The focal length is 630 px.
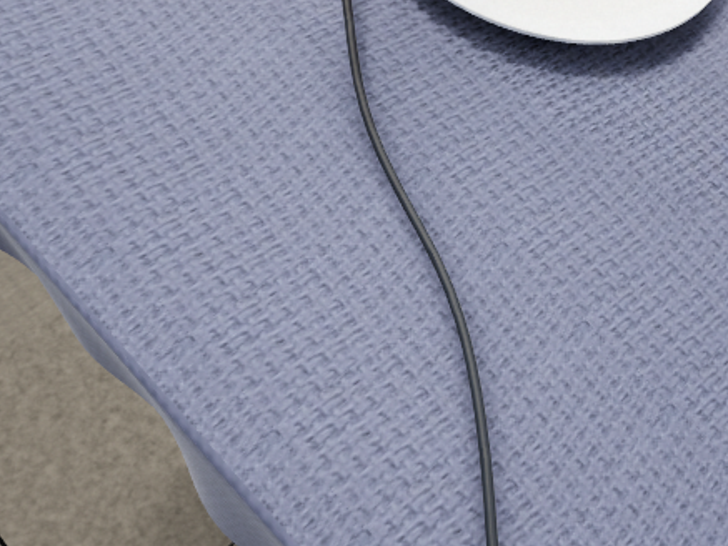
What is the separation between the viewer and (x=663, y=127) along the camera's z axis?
14.64 inches

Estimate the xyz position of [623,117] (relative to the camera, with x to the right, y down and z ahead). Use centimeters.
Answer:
(15.9, -9.0, 37.5)

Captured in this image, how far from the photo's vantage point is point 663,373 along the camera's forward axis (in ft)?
0.97

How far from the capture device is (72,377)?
3.472ft

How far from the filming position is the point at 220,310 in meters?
0.31

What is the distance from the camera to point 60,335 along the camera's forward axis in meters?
1.09

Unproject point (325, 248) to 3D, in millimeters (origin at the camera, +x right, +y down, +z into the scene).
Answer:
(-14, -8, 329)

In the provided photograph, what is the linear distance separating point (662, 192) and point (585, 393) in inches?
5.33

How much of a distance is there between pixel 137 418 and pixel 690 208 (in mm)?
900

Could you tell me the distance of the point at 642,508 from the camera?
265 millimetres

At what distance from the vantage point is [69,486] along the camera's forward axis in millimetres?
977

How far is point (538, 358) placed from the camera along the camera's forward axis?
0.30 m

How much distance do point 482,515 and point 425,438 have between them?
4.3 centimetres

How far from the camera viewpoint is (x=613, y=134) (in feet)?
1.21

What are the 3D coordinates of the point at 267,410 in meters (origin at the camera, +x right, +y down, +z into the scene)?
(-0.040, 0.065, 0.289)
